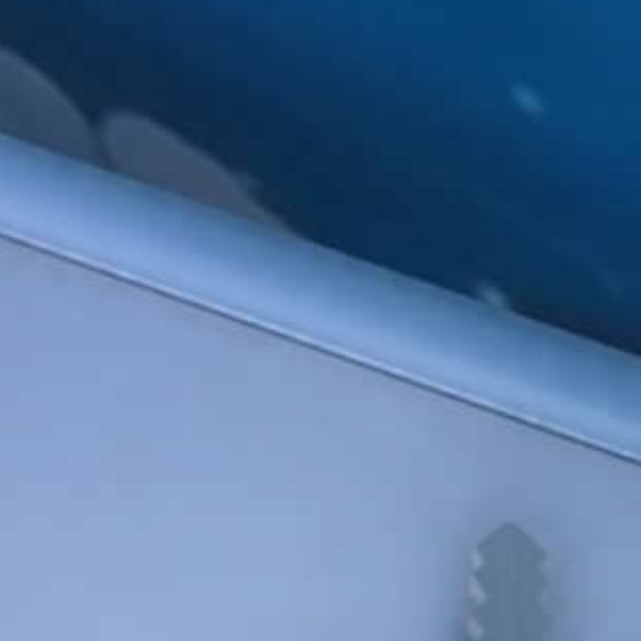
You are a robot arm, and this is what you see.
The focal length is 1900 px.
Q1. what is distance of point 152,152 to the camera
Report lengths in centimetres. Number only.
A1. 27.7

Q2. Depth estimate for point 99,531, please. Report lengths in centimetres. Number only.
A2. 14.9

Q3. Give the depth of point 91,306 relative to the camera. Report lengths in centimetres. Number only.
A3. 16.0

